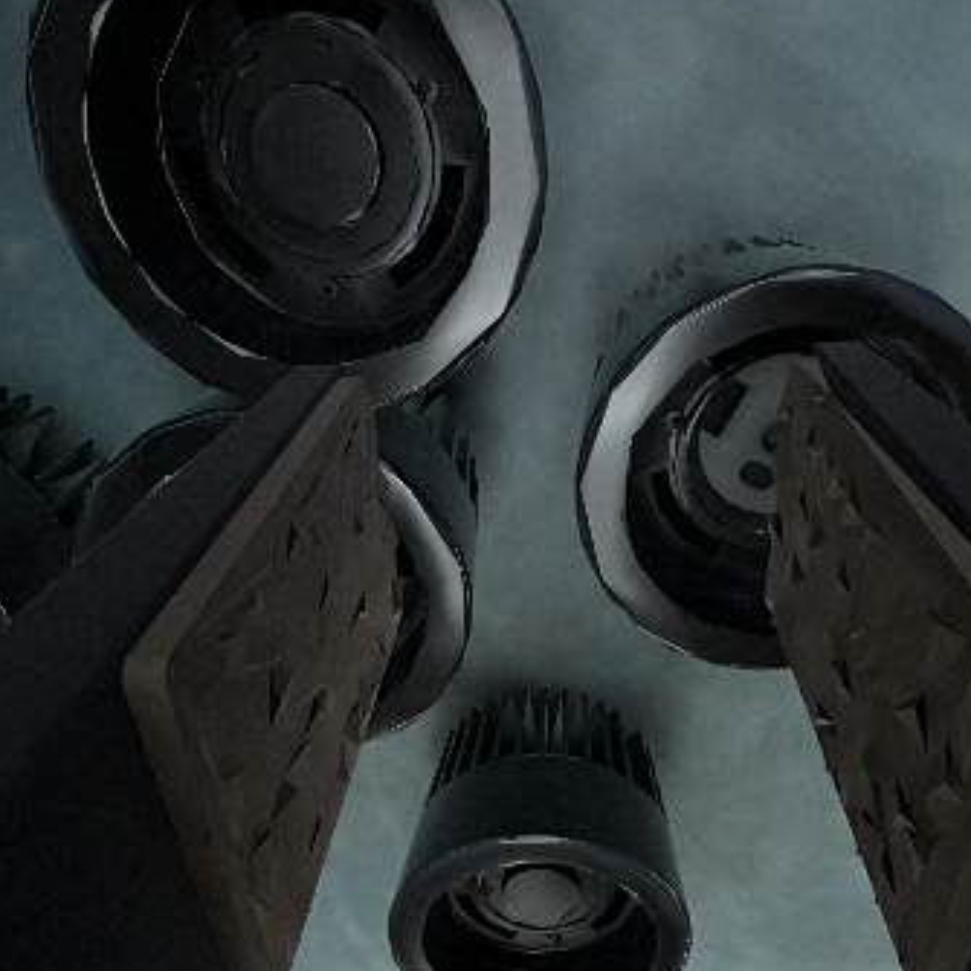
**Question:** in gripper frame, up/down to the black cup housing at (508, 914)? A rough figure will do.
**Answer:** 12 centimeters down

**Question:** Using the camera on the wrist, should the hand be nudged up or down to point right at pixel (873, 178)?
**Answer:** up

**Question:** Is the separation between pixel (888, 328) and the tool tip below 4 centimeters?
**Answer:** no

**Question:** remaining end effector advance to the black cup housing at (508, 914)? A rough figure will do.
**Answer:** roughly 5 centimeters

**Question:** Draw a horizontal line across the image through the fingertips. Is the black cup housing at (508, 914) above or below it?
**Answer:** below

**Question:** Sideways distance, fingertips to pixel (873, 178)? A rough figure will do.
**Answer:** 5 centimeters right

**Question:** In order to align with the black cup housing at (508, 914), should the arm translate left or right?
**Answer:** left

